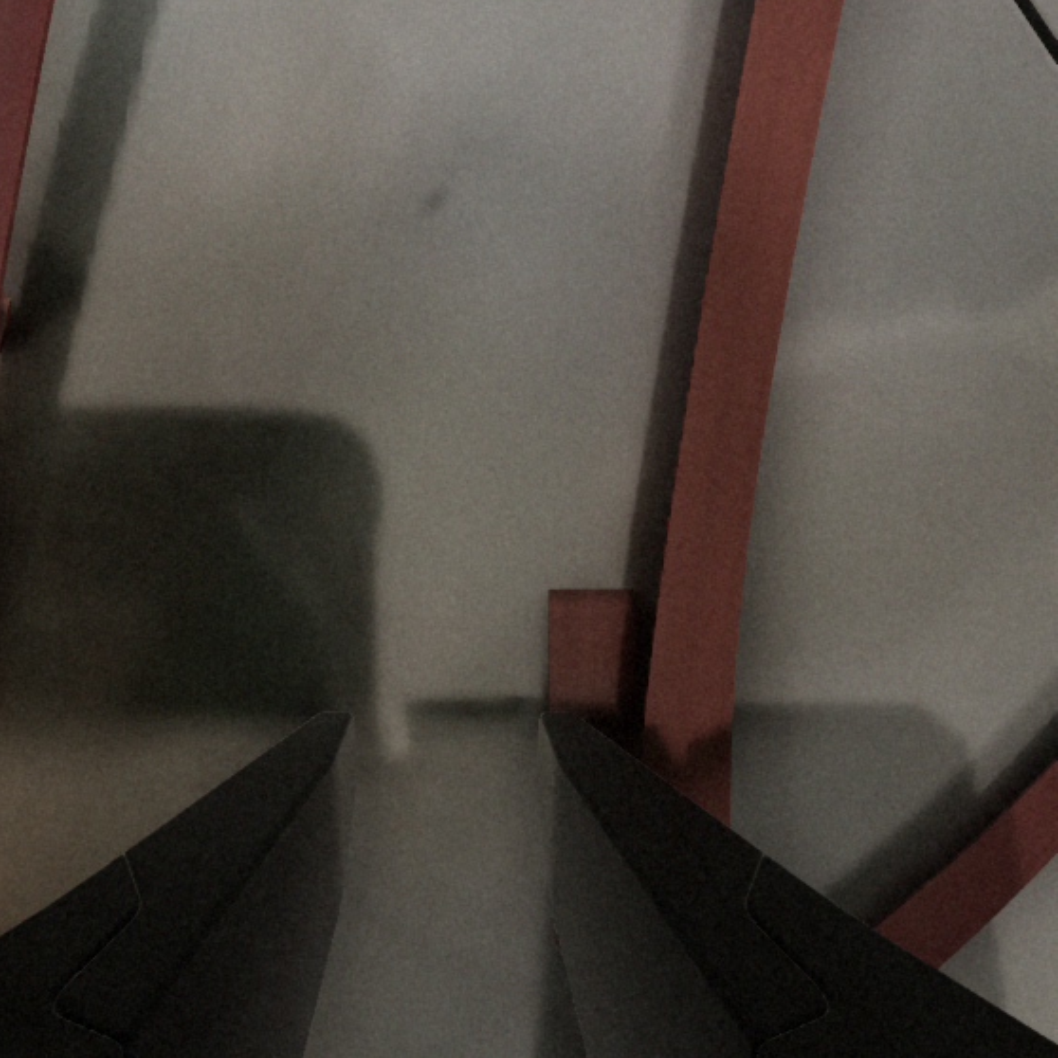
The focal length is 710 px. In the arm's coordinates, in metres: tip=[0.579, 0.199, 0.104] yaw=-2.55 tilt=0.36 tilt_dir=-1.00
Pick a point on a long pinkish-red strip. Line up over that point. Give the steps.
Long pinkish-red strip: pixel (801, 27)
Where the gripper would land: (446, 737)
Error right in the image ≈ 0.047 m
Error up in the image ≈ 0.096 m
Image right, in the arm's axes = (cos(yaw), sin(yaw)) = (cos(-2.55), sin(-2.55)) = (-0.830, -0.558)
Image up, in the arm's axes = (-sin(yaw), cos(yaw)) = (0.558, -0.830)
Move = error right * image right + error up * image up = 0.047 * (-0.830, -0.558) + 0.096 * (0.558, -0.830) = (0.015, -0.106) m
New position = tip + move = (0.579, 0.199) + (0.015, -0.106) = (0.594, 0.093) m
Distance to move = sqrt(0.015^2 + (-0.106)^2) = 0.107 m
Lined up to begin with (within 0.02 m)? 0.107 >= 0.02, so no
